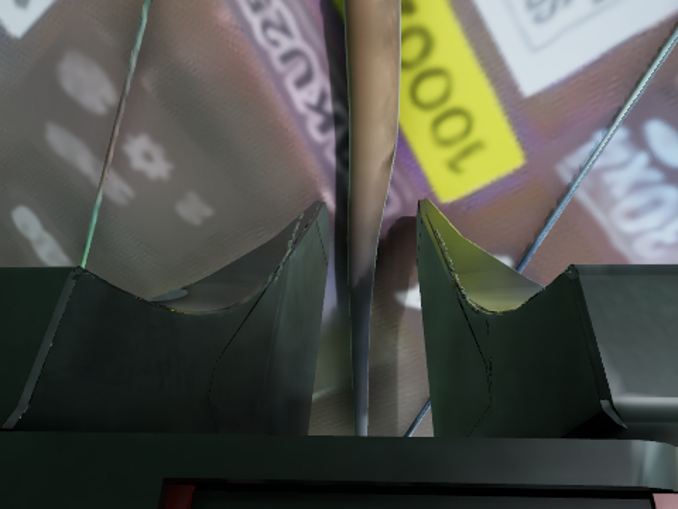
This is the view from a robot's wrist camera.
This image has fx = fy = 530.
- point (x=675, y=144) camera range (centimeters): 12.9
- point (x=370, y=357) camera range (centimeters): 17.7
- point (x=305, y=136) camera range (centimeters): 15.7
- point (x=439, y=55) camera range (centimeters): 13.9
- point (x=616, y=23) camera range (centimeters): 12.5
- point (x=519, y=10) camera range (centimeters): 13.0
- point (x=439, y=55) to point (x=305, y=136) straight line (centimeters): 4.5
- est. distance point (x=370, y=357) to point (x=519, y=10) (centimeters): 11.2
